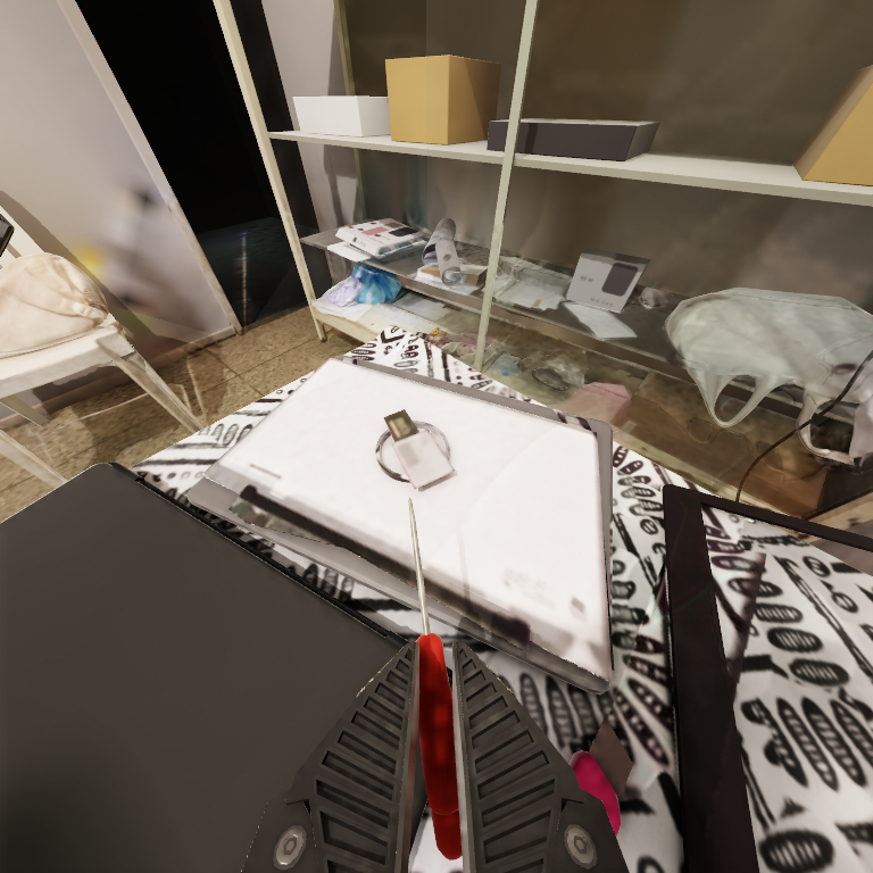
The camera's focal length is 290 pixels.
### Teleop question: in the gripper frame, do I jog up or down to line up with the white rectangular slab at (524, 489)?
up

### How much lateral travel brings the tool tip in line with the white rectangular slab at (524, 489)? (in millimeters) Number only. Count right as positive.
72

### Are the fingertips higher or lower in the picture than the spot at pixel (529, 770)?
higher

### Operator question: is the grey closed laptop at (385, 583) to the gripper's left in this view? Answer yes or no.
yes

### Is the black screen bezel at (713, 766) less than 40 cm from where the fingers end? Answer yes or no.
yes

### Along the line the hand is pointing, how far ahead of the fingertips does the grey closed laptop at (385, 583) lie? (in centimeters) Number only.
8.7

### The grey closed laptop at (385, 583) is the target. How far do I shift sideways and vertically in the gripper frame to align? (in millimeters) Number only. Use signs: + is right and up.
(-33, -20)

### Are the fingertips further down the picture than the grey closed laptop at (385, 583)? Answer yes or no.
yes

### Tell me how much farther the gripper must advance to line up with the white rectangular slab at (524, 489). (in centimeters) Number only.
13.6

